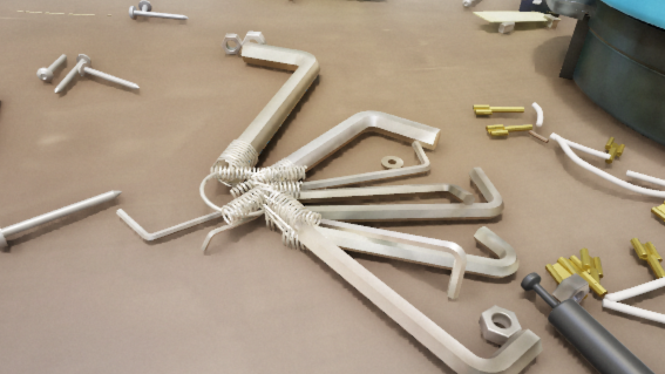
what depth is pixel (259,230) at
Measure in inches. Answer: approximately 6.0 inches
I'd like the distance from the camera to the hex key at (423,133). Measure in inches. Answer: approximately 7.5 inches
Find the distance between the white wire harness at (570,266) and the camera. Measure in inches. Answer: approximately 5.4 inches
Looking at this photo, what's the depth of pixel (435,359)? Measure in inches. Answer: approximately 4.5 inches
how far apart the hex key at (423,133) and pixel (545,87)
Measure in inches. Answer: approximately 3.9 inches
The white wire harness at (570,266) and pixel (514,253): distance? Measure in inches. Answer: approximately 0.7 inches
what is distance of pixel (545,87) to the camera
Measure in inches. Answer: approximately 9.7 inches
